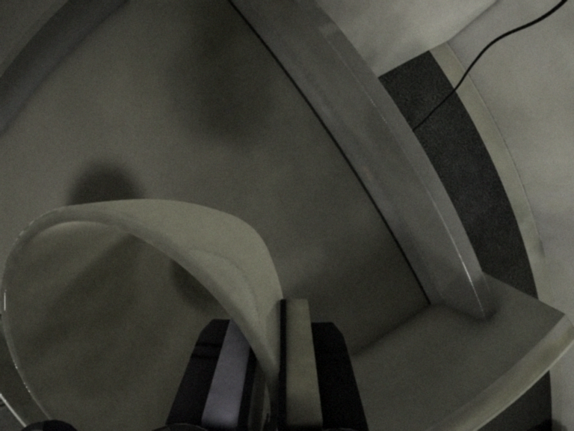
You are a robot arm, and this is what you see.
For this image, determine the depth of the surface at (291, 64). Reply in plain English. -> The surface at (291, 64) sits about 221 mm away.
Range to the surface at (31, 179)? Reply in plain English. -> 238 mm.
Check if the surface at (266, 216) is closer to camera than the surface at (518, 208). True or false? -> true
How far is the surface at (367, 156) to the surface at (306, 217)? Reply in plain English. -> 70 mm or so.
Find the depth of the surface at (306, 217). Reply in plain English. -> Approximately 242 mm.
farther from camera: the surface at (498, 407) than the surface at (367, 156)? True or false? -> false
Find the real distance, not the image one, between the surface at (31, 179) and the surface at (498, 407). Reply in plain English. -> Estimated: 457 mm.
